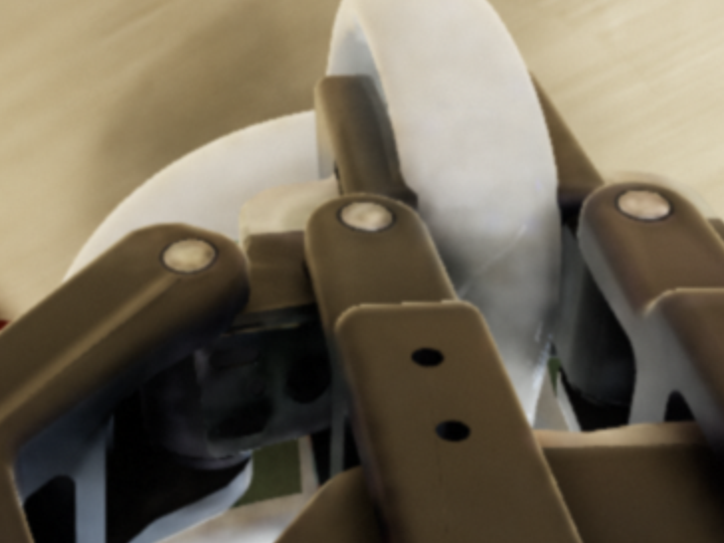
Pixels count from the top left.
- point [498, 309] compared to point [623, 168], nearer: Point [498, 309]
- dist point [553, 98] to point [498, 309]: 4.7 inches
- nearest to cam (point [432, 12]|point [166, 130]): Point [432, 12]
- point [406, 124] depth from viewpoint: 5.4 inches
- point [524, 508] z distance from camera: 3.3 inches
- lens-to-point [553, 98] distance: 9.8 inches
